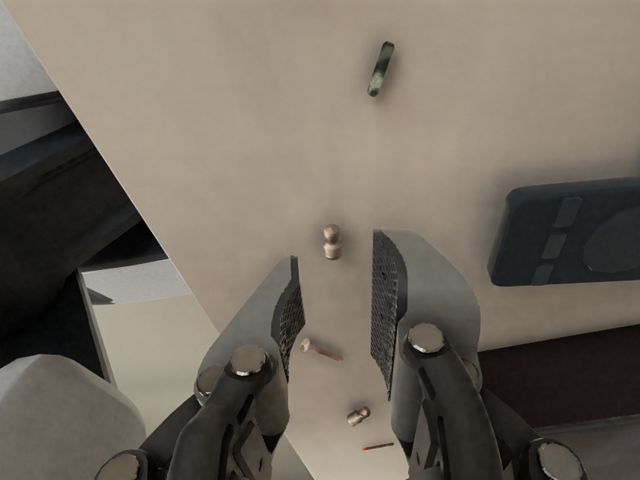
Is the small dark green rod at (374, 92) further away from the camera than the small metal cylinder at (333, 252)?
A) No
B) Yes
A)
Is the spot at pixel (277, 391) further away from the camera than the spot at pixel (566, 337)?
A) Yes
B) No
B)
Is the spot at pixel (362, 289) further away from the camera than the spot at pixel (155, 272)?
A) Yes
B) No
B)
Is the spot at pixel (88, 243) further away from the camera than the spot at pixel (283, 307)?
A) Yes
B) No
A)
